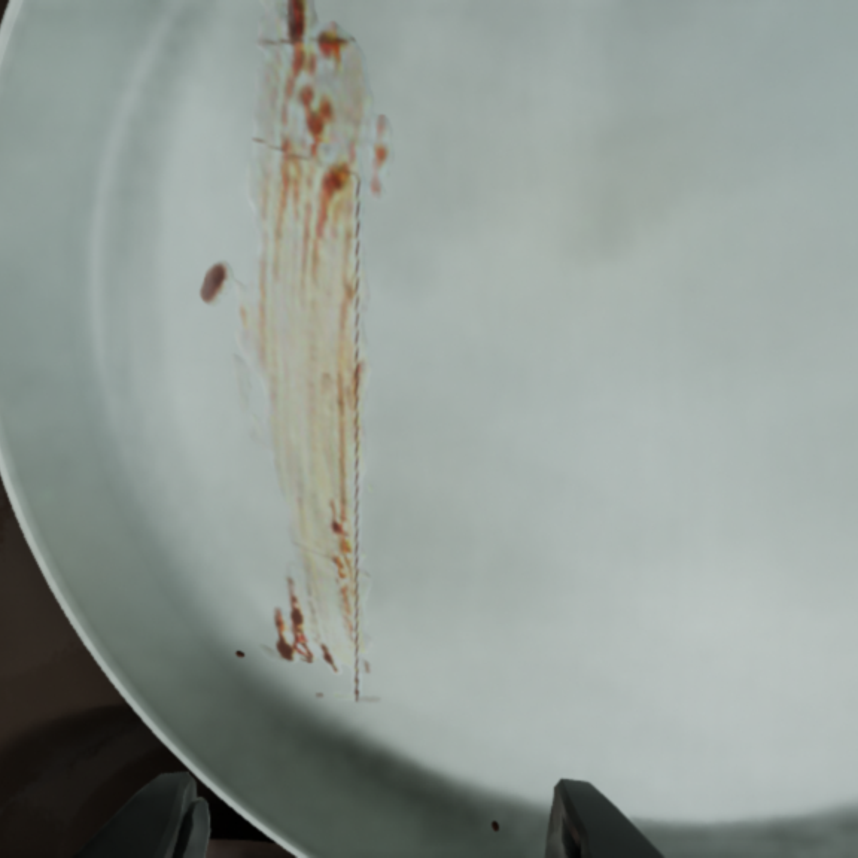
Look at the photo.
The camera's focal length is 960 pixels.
[request] How far should you strafe to line up with the spot at 42,709? Answer in m.
[reply] left by 0.07
[request] How far should you strafe to line up with the spot at 54,809? Answer in m.
[reply] left by 0.07
[request] if the hand moves 0.041 meters straight ahead, does it still fall short of the spot at 54,809
[reply] Yes
[request] I need the approach-axis distance from the fingertips to the spot at 42,709. Answer in m. Digits only.
[reply] 0.09
[request] Are the gripper fingertips closer than 0.06 meters to the spot at 310,727?
[reply] No
